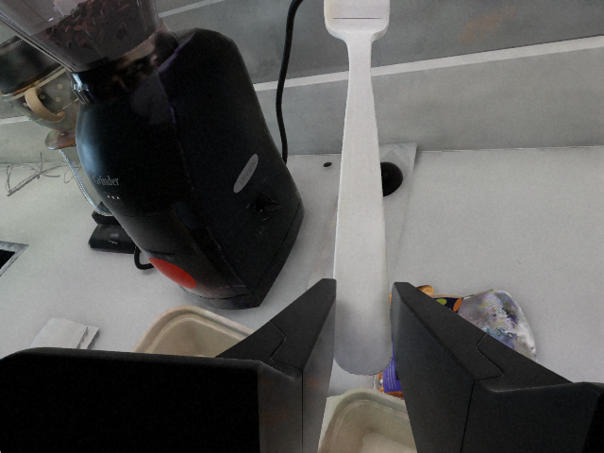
**How far does the TCP still need to travel forward to reach the level of the black coffee grinder at (228, 190)?**
21.3 cm.

**Looking at the image, how far left or right of the fingertips is the black coffee grinder at (228, 190)?**
Left 9.6 cm.

